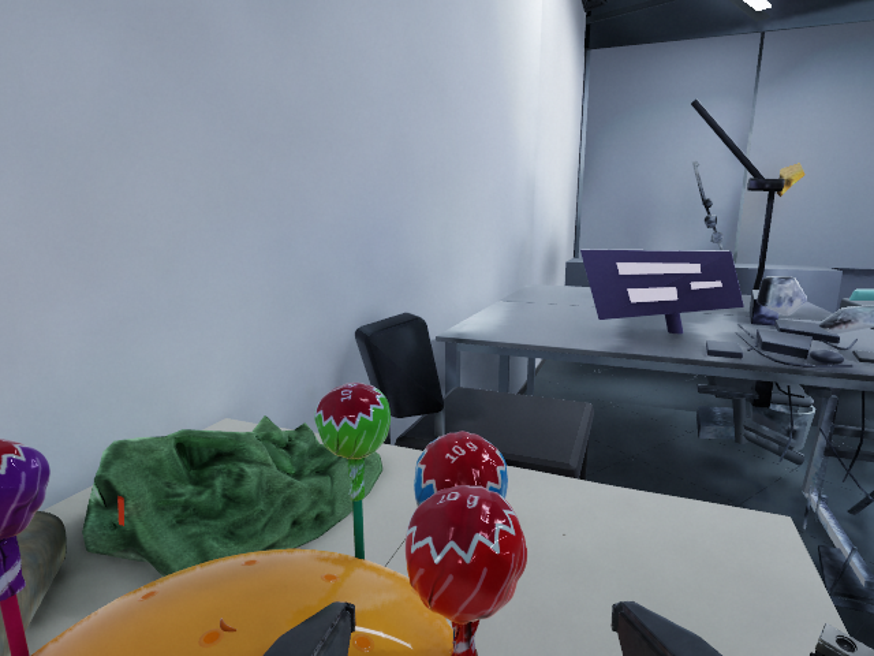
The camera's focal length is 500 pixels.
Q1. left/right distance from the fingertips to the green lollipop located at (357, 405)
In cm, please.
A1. left: 3.9 cm

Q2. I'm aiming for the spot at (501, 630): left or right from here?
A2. right

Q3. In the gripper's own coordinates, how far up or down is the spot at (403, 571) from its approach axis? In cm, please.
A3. down: 25.8 cm

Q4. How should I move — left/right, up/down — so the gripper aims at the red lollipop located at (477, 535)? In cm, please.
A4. left: 0.0 cm and up: 0.4 cm

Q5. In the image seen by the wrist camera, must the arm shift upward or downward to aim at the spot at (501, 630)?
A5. down

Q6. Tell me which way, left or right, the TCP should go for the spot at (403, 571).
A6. left

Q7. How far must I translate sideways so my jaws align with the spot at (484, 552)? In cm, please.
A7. right: 0.1 cm

